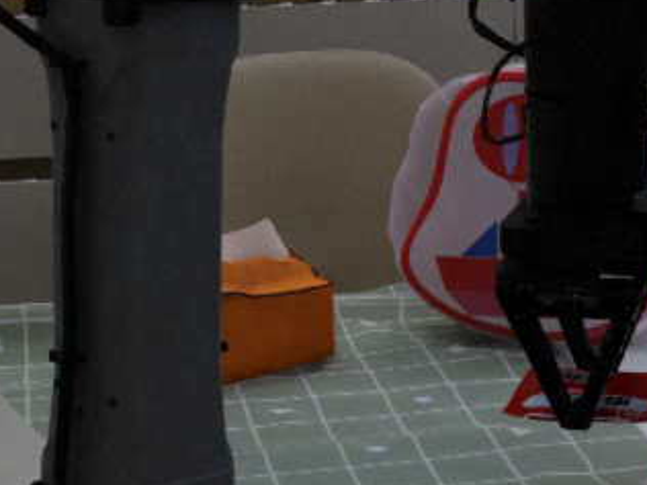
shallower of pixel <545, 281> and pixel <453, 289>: Pixel <545, 281>
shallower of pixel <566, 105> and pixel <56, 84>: Pixel <56, 84>
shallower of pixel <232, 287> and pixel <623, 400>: Pixel <623, 400>
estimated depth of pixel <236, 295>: 1.35 meters
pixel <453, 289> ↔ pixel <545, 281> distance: 0.58 meters
